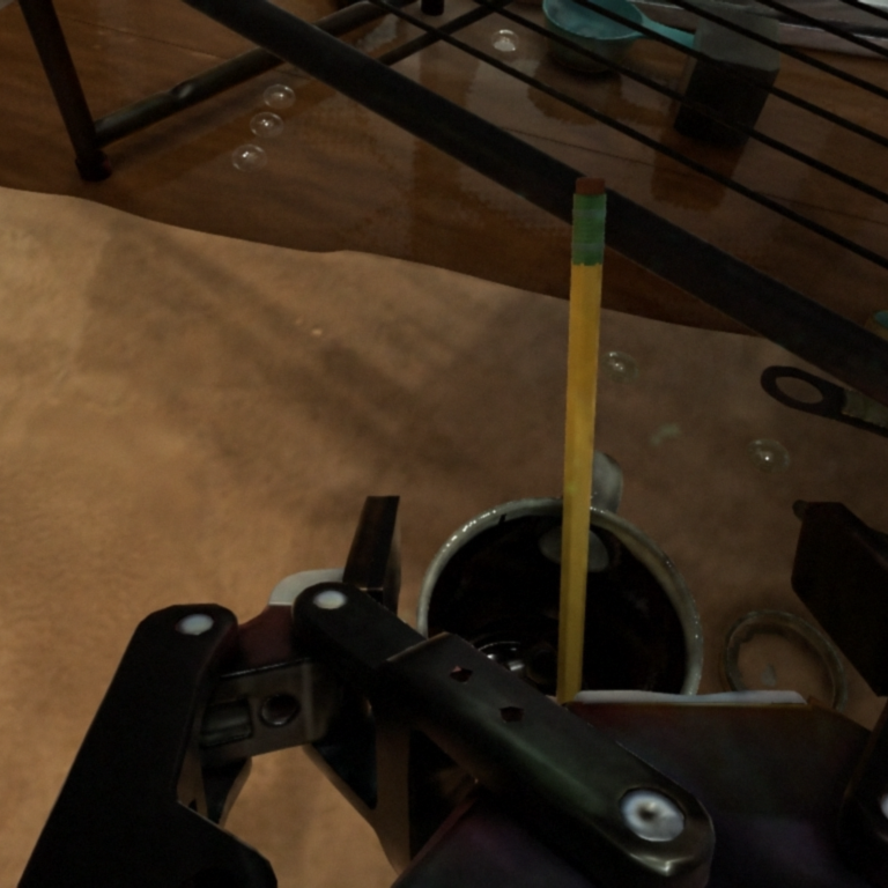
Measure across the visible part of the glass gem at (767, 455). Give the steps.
Physical span ~ 1.9 cm
Opposite edges: (748, 446), (788, 466)
Apparent span = sqrt((788 - 748)**2 + (466 - 446)**2) = 45 px
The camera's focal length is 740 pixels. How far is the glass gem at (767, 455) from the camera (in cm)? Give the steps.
Distance = focal length * physical span / apparent span = 740 * 1.9 / 45 = 31.2 cm
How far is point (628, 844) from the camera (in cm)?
6.7
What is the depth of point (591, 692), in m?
0.099
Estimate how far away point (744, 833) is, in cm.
7.7
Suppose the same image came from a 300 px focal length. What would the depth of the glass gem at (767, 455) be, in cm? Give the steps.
Distance = focal length * physical span / apparent span = 300 * 1.9 / 45 = 12.7 cm
